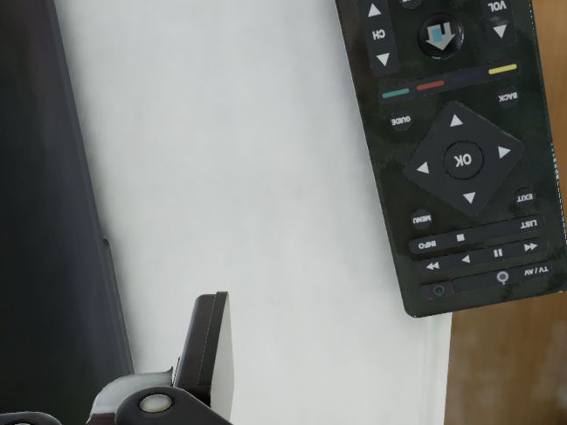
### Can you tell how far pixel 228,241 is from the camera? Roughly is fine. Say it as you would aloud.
Twenty-nine centimetres

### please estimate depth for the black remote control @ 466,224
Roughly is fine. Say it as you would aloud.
Twenty-five centimetres

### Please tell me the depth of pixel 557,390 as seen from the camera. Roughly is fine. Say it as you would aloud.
Ninety-nine centimetres

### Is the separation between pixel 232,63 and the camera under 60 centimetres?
Yes

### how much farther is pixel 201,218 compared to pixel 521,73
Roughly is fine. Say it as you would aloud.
Five centimetres

